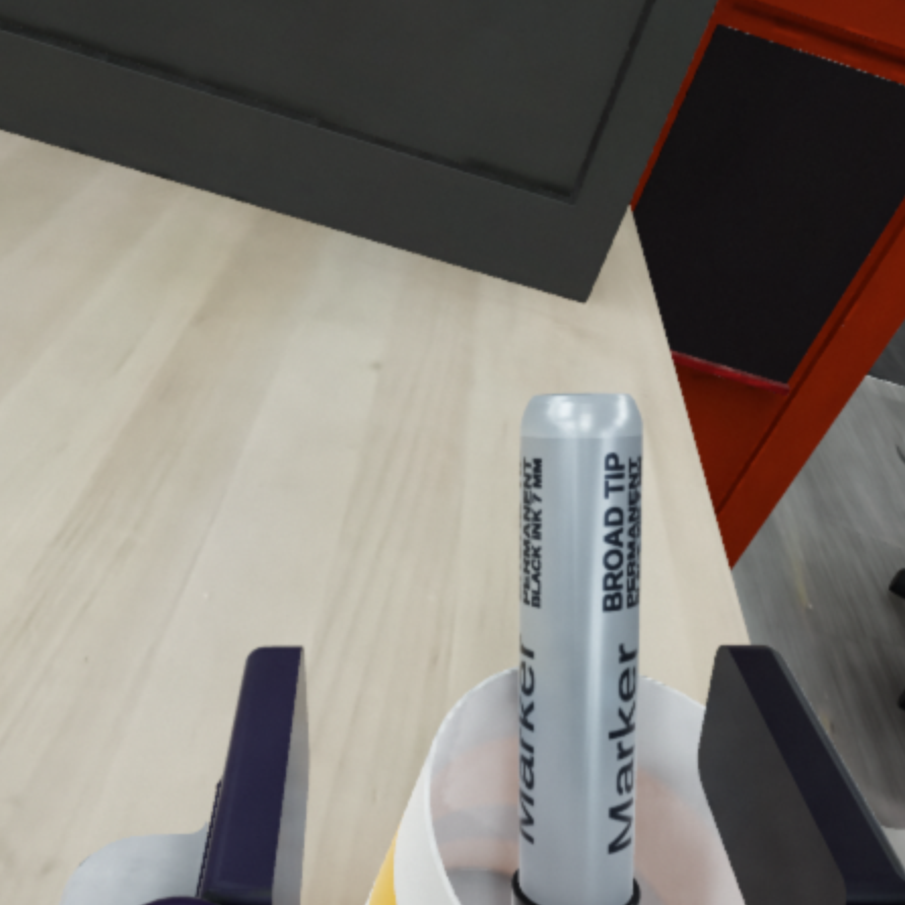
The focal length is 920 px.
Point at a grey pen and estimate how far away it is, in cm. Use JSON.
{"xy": [571, 644], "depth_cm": 15.3}
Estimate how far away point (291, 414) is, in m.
0.36
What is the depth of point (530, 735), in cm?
16.0
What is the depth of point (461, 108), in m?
0.47
